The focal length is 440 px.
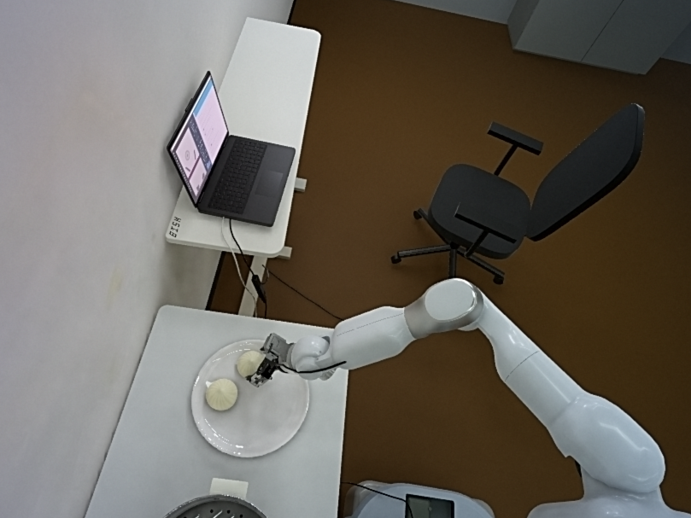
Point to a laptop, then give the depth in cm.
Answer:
(257, 184), 140.2 cm

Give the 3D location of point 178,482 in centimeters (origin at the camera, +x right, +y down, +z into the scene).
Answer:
(-41.4, 55.6, 107.2)

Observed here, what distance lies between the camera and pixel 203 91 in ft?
4.195

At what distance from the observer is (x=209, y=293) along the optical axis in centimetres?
208.8

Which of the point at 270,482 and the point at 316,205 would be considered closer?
the point at 270,482

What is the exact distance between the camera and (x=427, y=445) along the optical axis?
195.3 centimetres

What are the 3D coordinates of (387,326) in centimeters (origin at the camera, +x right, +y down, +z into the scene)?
(8.6, 13.9, 90.0)

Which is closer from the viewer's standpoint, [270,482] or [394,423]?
[270,482]

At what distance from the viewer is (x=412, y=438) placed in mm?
1957

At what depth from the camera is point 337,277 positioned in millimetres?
2324

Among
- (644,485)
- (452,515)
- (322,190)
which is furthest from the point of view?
(322,190)

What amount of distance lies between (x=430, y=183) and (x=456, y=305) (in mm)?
2089

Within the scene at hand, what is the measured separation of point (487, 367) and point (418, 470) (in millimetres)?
626

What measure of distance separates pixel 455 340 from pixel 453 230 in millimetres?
602

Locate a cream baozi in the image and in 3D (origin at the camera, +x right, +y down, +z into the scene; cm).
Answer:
(219, 393), at (-33.5, 35.7, 114.5)

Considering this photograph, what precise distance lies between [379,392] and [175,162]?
4.555 ft

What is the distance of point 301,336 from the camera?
4.359ft

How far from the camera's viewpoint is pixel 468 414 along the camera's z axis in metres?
2.059

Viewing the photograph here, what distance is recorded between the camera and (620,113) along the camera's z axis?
1732mm
